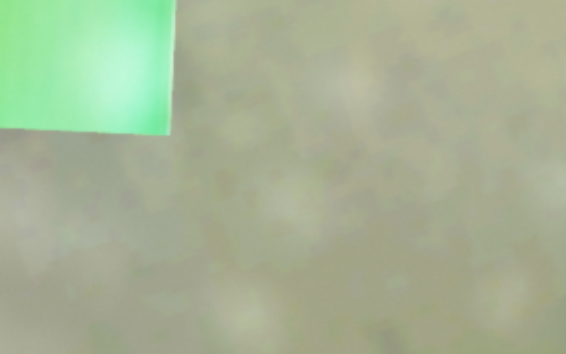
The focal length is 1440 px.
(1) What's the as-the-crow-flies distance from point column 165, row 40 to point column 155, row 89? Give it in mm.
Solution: 7 millimeters
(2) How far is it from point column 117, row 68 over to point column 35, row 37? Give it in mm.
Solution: 12 millimeters
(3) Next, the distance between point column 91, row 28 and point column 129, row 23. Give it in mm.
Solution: 6 millimeters
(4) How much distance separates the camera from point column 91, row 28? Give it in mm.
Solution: 195 millimeters
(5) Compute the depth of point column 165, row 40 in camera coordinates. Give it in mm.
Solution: 205 millimeters
